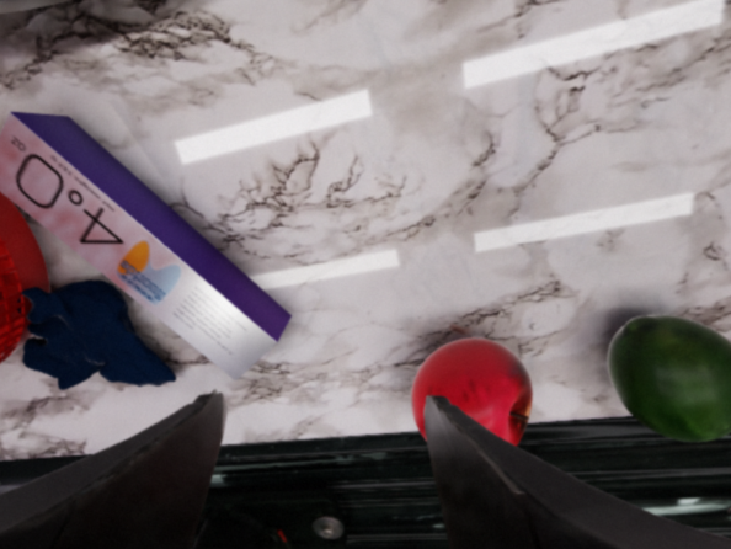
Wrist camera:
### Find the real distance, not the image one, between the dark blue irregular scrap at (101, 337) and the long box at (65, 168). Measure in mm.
Best guess: 126 millimetres.

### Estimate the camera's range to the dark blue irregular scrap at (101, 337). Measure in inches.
Its depth is about 10 inches.

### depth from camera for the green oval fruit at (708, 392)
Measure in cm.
Maybe 20 centimetres.

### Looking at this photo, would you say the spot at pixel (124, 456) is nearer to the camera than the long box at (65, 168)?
yes

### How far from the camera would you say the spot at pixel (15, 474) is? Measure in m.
About 0.35 metres.

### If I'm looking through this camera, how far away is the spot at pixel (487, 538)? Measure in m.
Its depth is about 0.07 metres.

